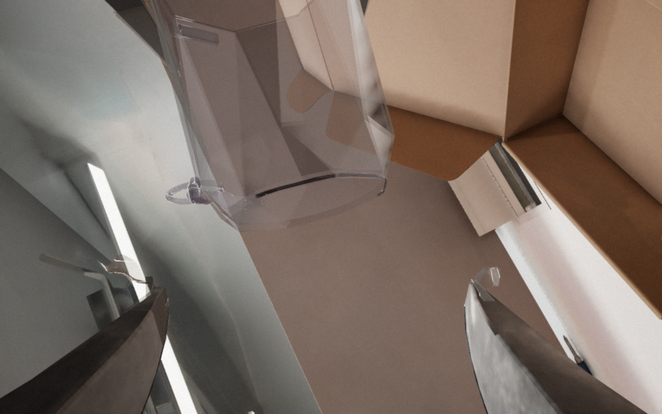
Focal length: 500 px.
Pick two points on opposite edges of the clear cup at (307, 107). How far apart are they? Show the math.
Actual span ≈ 7.2 cm
Edges: (179, 117), (385, 101)
Apparent span = √((385 − 179)² + (117 − 101)²) = 207 px
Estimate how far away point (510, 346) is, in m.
0.114
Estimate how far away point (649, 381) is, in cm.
52.2
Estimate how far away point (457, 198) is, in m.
0.670
